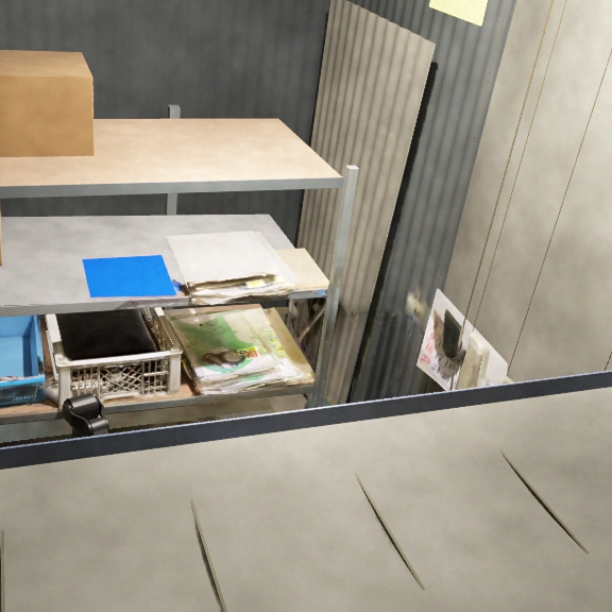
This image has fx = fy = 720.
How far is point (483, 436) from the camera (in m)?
1.092
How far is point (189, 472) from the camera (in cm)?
96.6
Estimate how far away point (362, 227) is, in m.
3.024
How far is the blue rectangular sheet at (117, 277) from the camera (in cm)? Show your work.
Physical size ≈ 22.2 cm
Endpoints: (86, 279), (168, 275)
Size in the image = √((168 - 86)² + (279 - 275)²) = 82 px
Depth = focal length × physical size / size in the image = 720 × 22.2 / 82 = 194.9 cm
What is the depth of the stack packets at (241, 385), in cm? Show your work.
Physical size ≈ 24.2 cm
Endpoints: (201, 393), (284, 377)
Size in the image = √((284 - 201)² + (393 - 377)²) = 85 px
Depth = focal length × physical size / size in the image = 720 × 24.2 / 85 = 205.0 cm
